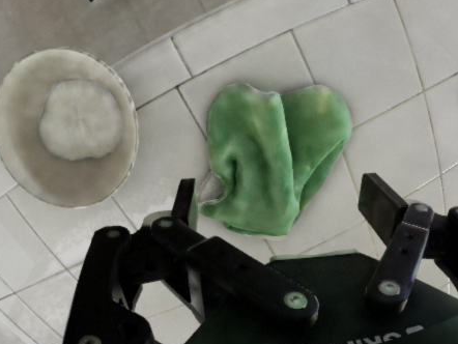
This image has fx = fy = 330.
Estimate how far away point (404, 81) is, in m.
0.298
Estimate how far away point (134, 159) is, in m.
0.229
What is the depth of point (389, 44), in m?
0.282
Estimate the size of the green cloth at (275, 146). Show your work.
True size ≈ 13.3 cm
Edge pixels: (264, 238), (283, 93)
Size in pixels = √((283 - 264)² + (238 - 93)²) = 146 px
